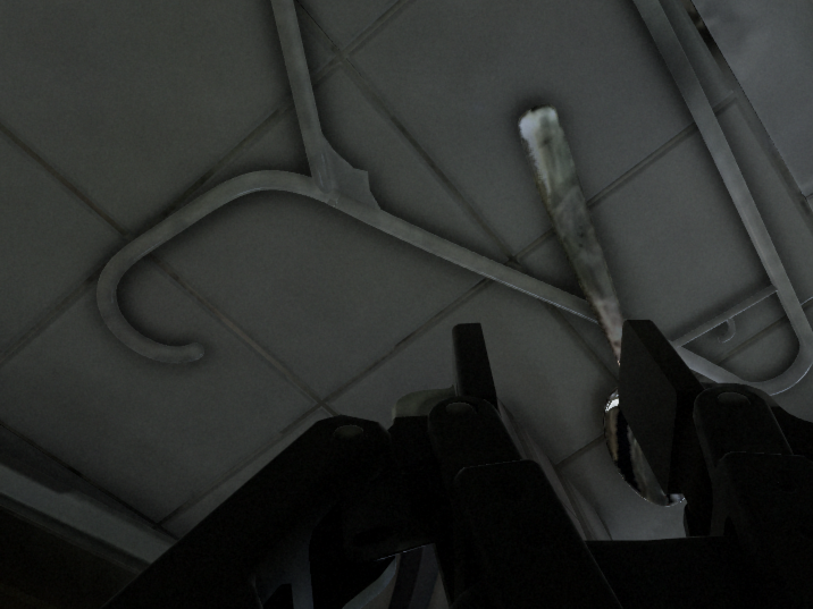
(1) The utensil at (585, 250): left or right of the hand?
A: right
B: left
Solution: A: right
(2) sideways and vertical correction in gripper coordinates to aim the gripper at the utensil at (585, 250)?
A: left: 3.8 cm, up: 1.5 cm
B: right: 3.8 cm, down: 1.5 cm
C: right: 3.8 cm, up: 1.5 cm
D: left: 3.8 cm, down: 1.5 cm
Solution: B: right: 3.8 cm, down: 1.5 cm
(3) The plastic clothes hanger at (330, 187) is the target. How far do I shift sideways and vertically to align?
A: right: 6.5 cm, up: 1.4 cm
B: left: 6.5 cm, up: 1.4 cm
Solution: B: left: 6.5 cm, up: 1.4 cm
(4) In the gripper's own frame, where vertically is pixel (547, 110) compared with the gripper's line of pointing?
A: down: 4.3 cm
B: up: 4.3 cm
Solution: B: up: 4.3 cm
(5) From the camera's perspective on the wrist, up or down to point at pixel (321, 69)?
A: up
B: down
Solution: A: up
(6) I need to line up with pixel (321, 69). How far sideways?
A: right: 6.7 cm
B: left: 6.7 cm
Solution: B: left: 6.7 cm
